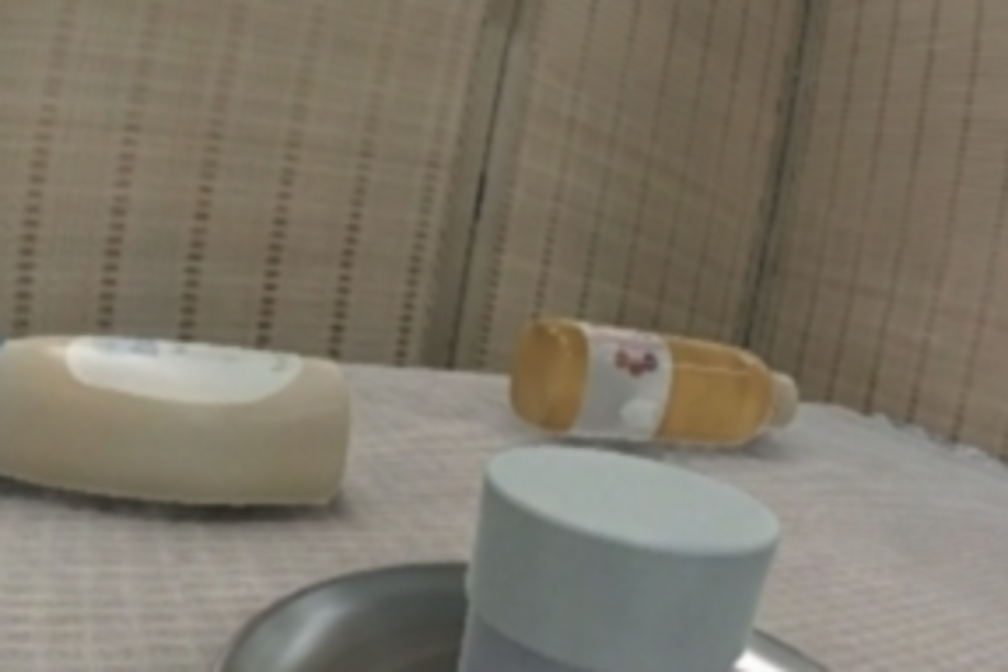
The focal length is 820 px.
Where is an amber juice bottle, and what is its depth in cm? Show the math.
Location: (586, 369)
Endpoints: (638, 440), (649, 333)
Span in pixels = √((649 − 638)² + (440 − 333)²) = 108 px
Actual span ≈ 5.8 cm
Distance = focal length × actual span / span in pixels = 820 × 5.8 / 108 = 44.0 cm
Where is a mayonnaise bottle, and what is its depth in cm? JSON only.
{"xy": [127, 400], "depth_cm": 21.7}
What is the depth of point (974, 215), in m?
0.746
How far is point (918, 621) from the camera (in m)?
0.257
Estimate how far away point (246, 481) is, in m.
0.235
